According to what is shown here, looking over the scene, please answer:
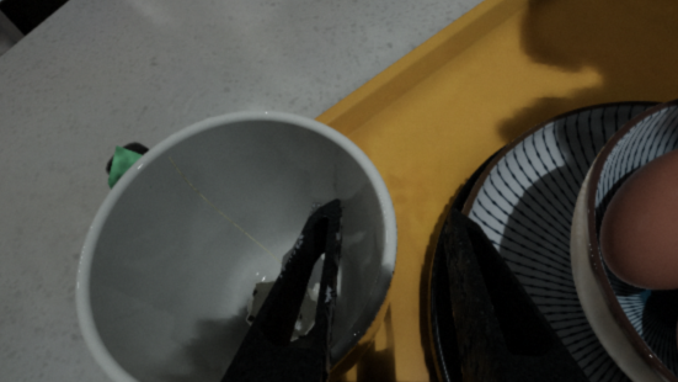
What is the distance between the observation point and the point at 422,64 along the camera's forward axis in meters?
0.259

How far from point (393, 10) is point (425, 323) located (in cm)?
20.9

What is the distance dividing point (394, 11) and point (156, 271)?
22.9 centimetres

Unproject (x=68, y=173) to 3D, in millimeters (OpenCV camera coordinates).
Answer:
(-157, -10, 263)

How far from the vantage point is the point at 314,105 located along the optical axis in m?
0.268

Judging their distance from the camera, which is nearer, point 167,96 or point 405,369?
point 405,369

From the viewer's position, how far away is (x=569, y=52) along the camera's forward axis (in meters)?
0.262

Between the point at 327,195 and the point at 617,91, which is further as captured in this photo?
the point at 617,91

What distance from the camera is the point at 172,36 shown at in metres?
0.305

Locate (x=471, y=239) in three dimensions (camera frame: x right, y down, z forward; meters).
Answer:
(0.034, 0.012, 0.109)

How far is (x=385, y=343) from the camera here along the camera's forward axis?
0.200m

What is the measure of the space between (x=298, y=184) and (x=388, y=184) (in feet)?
0.238

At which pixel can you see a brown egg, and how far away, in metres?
[645, 221], 0.137 metres

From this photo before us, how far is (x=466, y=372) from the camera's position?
0.088m

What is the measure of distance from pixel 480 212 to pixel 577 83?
126 millimetres

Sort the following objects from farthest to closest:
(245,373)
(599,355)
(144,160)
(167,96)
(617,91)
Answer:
(167,96), (617,91), (599,355), (144,160), (245,373)

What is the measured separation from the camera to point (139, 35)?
309 mm

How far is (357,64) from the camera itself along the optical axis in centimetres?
27.9
